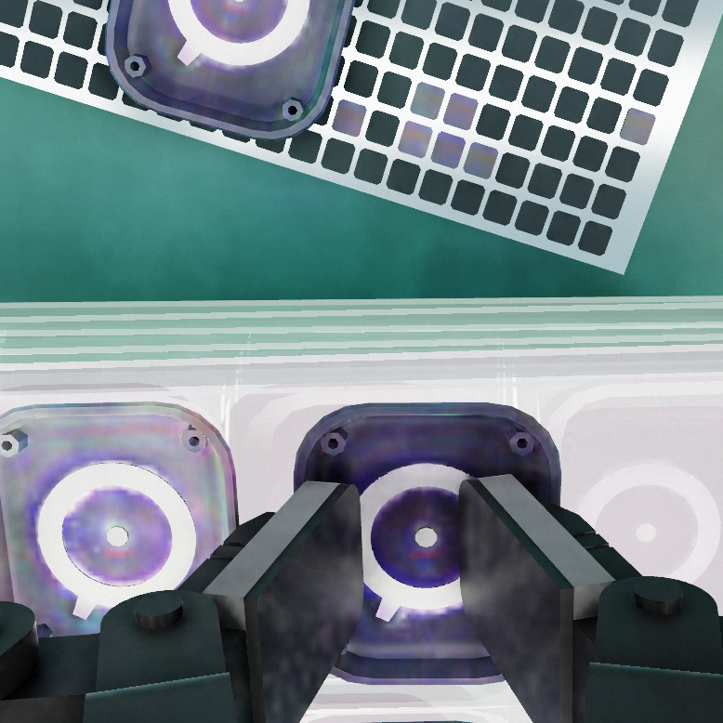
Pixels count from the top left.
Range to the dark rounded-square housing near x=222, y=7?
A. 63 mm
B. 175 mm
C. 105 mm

B. 175 mm

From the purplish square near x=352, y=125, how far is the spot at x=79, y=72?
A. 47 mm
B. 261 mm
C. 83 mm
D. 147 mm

A. 47 mm

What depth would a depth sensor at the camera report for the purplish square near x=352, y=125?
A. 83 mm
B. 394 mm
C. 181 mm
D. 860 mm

C. 181 mm

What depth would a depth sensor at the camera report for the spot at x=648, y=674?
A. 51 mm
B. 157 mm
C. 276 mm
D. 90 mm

D. 90 mm

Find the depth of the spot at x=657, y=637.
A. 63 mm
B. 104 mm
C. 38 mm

B. 104 mm

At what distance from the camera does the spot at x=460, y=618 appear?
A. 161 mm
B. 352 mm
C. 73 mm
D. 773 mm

A. 161 mm

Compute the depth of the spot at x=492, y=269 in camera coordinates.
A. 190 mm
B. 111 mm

A. 190 mm

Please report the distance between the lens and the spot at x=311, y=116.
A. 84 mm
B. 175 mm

B. 175 mm

